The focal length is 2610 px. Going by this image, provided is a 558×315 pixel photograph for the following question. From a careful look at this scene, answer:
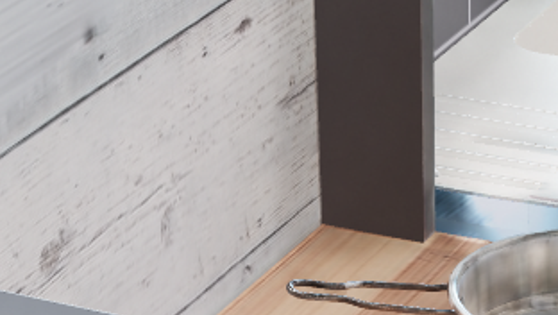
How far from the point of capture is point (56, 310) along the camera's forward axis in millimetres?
591

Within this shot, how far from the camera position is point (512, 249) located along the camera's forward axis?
0.964 m

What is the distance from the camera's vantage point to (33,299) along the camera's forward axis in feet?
1.957

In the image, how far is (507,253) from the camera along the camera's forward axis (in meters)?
0.963

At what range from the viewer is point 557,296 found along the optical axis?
976 mm
